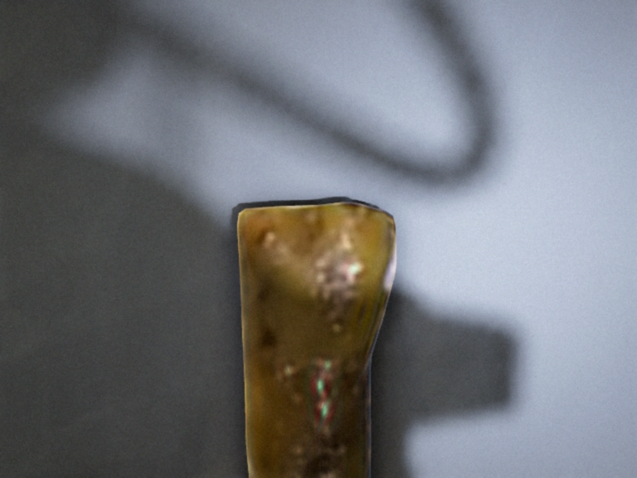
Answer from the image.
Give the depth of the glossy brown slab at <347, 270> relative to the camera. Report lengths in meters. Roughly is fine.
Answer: 0.12
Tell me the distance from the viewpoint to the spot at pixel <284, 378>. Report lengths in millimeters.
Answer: 118
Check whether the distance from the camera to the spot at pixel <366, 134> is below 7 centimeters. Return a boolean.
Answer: False
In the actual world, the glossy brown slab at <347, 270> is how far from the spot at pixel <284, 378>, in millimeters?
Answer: 22
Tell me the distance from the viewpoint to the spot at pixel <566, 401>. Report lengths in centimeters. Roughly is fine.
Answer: 13
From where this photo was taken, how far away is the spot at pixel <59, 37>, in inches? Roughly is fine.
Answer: 5
